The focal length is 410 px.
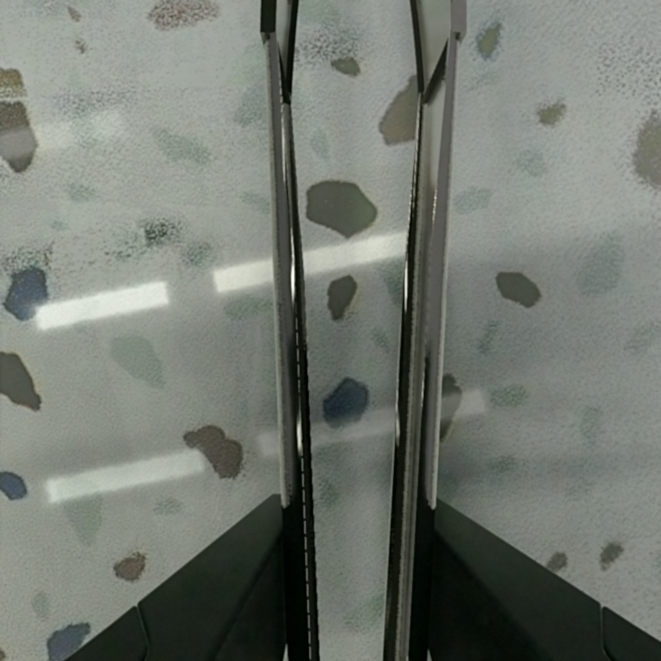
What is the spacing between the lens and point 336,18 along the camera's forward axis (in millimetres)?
119

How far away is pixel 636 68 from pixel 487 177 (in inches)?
2.09

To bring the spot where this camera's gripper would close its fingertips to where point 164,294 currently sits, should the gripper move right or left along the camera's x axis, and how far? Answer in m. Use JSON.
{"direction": "left", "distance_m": 0.050}

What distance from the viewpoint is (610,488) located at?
0.12m

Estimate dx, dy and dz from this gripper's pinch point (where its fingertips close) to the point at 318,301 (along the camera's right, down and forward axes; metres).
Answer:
(-0.006, -0.043, 0.045)

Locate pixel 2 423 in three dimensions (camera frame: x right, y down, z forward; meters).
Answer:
(-0.095, 0.027, 0.120)

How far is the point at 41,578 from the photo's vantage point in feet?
0.40

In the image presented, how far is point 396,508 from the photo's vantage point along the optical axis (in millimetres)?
74

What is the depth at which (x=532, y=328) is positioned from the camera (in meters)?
0.12

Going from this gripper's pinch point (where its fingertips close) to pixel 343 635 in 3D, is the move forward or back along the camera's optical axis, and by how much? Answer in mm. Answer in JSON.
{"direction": "forward", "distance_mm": 46}

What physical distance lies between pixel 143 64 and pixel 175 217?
45mm

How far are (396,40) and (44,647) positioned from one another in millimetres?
204

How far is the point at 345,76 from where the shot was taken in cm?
11.9

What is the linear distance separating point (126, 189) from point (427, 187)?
93 mm

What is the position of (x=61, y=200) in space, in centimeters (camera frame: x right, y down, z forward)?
(-7.8, -3.7, 11.9)

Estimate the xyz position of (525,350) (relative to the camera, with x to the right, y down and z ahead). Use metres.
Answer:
(0.057, 0.006, 0.121)

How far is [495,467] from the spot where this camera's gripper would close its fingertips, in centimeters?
6.5

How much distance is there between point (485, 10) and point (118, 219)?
0.12 metres

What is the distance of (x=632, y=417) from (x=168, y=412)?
0.14m

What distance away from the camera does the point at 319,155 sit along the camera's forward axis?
119 mm

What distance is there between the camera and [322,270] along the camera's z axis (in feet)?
0.39

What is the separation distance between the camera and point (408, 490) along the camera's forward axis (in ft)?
0.23
